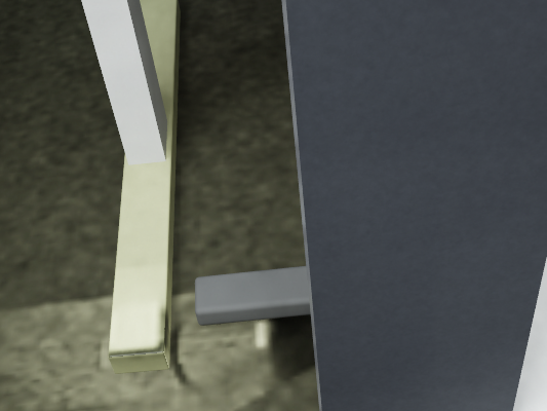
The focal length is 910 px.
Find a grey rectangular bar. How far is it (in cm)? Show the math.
Position in the image: (212, 304)
Edges: (248, 271), (253, 320)
Size in pixels = √((253 - 248)² + (320 - 271)²) = 49 px
True size ≈ 5.9 cm
Depth = focal length · true size / size in pixels = 910 · 5.9 / 49 = 109.6 cm
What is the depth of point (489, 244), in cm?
52.5
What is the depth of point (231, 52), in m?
1.389
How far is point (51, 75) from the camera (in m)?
1.401
